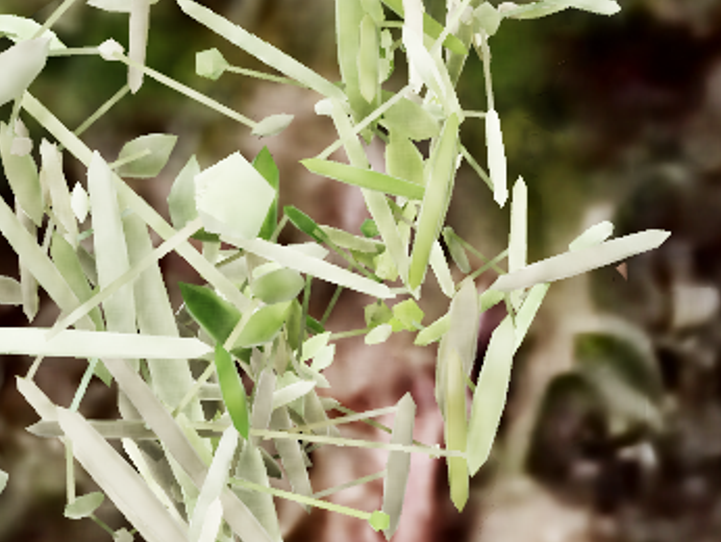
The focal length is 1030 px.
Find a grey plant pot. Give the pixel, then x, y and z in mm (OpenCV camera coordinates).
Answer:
(361, 428), at (0, 20, 130)

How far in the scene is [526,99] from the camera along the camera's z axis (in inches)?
5.48

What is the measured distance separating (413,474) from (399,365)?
1.4 centimetres

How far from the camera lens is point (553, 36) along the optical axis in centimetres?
13.6

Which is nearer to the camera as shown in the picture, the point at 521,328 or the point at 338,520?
the point at 521,328

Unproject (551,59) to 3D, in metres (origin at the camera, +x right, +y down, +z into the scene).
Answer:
(0.025, -0.028, 0.136)

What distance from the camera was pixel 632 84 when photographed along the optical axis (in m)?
0.14

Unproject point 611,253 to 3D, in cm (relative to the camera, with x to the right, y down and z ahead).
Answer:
(2.0, -0.1, 8.1)

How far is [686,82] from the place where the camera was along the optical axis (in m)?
0.14

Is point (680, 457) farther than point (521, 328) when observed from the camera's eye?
Yes

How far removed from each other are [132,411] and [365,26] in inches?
1.48

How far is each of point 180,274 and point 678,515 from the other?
0.238ft

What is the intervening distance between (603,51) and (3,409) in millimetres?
90

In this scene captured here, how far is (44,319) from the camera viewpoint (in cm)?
13.2

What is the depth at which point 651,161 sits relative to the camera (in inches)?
5.47

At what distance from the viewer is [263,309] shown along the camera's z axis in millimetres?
64

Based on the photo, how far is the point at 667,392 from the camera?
0.13 m
